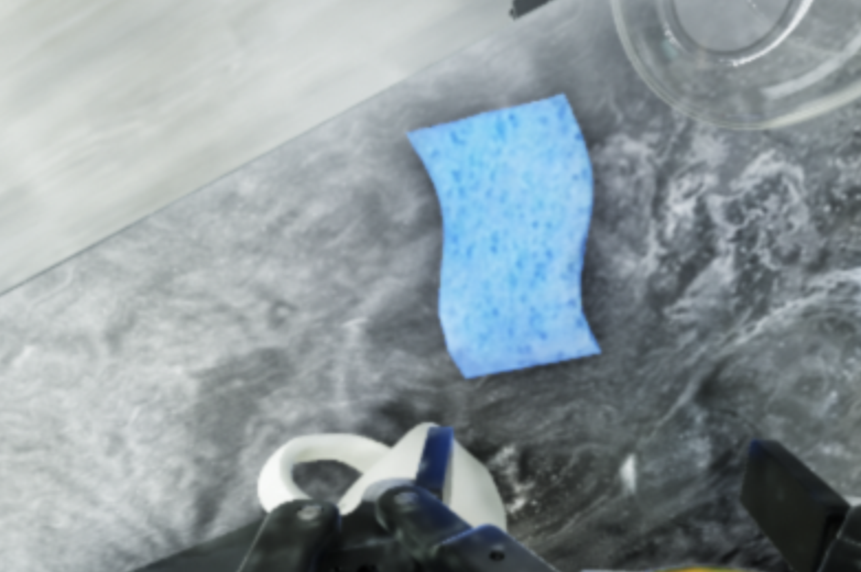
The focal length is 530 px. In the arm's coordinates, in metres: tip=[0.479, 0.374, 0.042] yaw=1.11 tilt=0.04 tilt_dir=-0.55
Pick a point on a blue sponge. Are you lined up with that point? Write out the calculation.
Blue sponge: at (503, 240)
Spot straight below the gripper: (559, 351)
Gap right in the image ≈ -0.029 m
Gap up in the image ≈ 0.052 m
Image right, in the arm's axes = (cos(yaw), sin(yaw)) = (cos(1.11), sin(1.11)) = (0.445, 0.896)
Image up, in the arm's axes = (-sin(yaw), cos(yaw)) = (-0.896, 0.445)
Move = gap right × image right + gap up × image up = -0.029 × (0.445, 0.896) + 0.052 × (-0.896, 0.445) = (-0.059, -0.003) m
Goal = tip + move = (0.479, 0.374) + (-0.059, -0.003) = (0.420, 0.371) m
Distance to move = √((-0.059)² + (-0.003)²) = 0.059 m
Lined up (within 0.02 m)? 0.059 ≥ 0.02, so no
